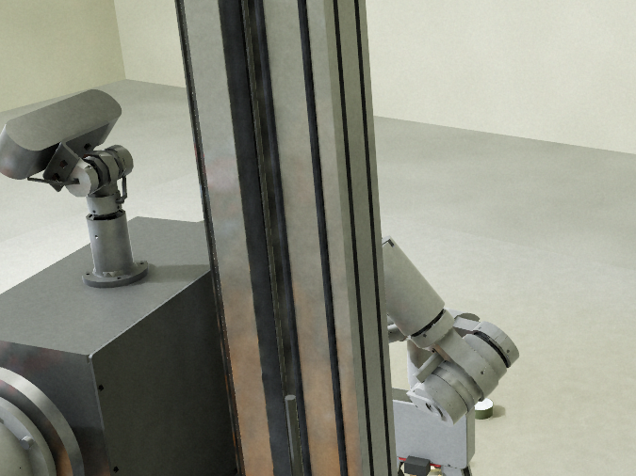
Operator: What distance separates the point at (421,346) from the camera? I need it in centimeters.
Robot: 144.3 cm.
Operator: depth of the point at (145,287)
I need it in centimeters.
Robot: 106.1 cm, roughly.
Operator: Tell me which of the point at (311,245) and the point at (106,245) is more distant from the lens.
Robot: The point at (106,245), I'd say.
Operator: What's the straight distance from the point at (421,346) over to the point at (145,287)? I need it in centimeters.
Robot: Somewhere around 50.6 cm.
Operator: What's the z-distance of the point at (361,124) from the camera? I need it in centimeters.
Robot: Around 91.8 cm.
